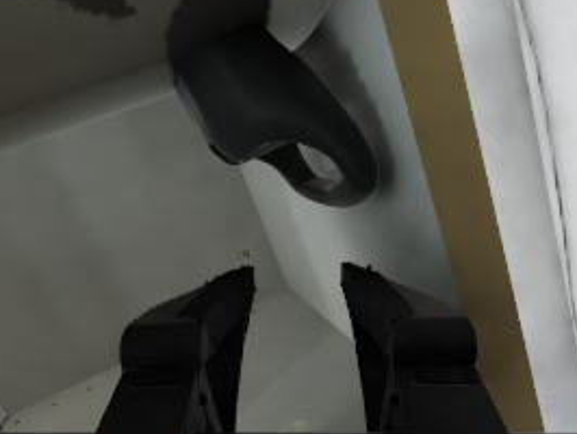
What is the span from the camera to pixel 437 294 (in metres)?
0.139

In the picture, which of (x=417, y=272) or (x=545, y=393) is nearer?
(x=417, y=272)

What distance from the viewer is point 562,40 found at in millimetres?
455

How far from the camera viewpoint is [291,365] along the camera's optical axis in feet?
0.873

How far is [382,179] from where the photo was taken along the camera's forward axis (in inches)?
5.76

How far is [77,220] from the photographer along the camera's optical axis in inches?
14.88

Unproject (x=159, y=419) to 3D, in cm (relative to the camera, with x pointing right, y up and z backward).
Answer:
(-2.4, -3.9, -7.5)

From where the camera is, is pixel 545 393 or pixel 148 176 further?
pixel 545 393

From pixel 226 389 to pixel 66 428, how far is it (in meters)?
0.255

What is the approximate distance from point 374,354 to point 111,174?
32.2cm

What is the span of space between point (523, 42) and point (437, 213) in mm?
472

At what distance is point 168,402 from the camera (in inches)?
3.10

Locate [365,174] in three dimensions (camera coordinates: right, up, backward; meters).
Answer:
(0.023, 0.011, -0.129)

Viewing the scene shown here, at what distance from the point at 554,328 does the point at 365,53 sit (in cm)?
57.2

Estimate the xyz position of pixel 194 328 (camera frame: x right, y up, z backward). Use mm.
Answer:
(-20, -25, -89)

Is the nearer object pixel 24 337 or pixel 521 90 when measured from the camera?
pixel 24 337

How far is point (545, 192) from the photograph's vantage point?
0.526m

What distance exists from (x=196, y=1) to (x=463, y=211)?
0.089 m

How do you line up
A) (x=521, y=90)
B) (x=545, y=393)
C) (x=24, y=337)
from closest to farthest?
(x=24, y=337)
(x=521, y=90)
(x=545, y=393)

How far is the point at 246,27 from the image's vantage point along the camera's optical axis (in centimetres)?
12.7

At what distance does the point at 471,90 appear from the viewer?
491mm

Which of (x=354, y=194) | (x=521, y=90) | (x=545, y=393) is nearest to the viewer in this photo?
(x=354, y=194)

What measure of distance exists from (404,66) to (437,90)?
0.011 meters
